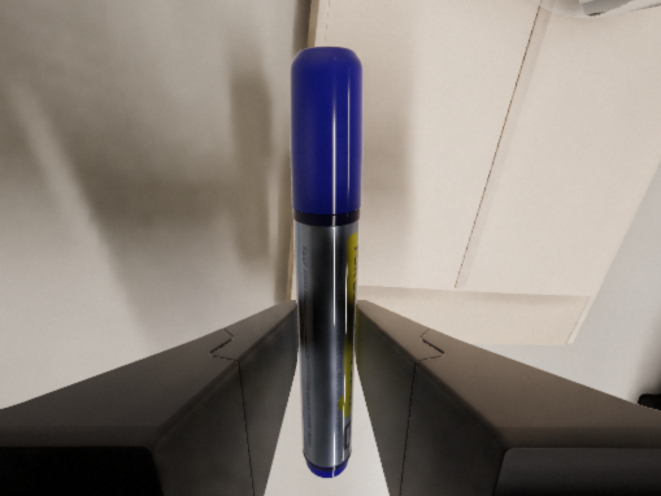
When you look at this photo, can you tell me which of the two, the blue marker at (330, 317) or the surface at (183, 412), is positioned farther away from the camera that took it?
=> blue marker at (330, 317)
the surface at (225, 88) further from lens than the surface at (96, 361)
Answer yes or no.
=> no
How much more distant than the surface at (320, 178) is the surface at (396, 283)? (Unit: inches) Digits only.
=> 3.9
What's the depth to the surface at (361, 429)? (Unit: inches) Digits only.
=> 10.1
From where this photo was taken, how far away is the surface at (109, 412)? (Unit: inches) Digits only.
=> 1.4
